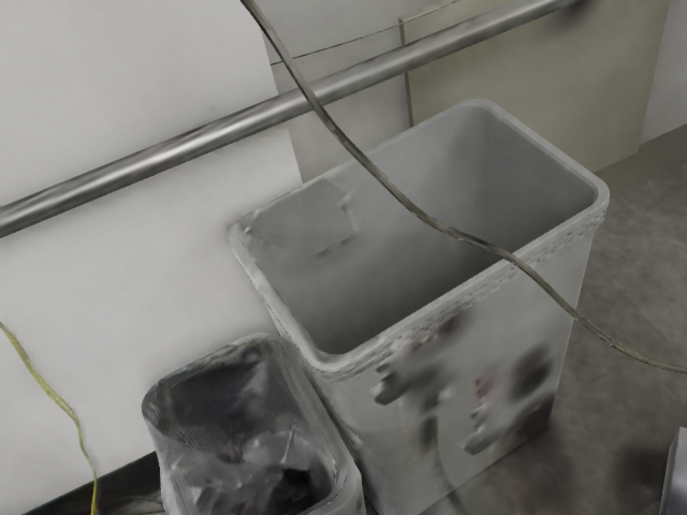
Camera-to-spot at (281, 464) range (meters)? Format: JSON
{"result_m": 1.20}
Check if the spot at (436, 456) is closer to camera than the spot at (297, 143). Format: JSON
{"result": true}
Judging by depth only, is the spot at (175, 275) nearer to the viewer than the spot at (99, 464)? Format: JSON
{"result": true}
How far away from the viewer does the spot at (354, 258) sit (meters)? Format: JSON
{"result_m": 1.31}
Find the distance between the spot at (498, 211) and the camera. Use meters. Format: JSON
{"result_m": 1.33}
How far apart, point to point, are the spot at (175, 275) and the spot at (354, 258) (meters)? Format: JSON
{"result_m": 0.33}
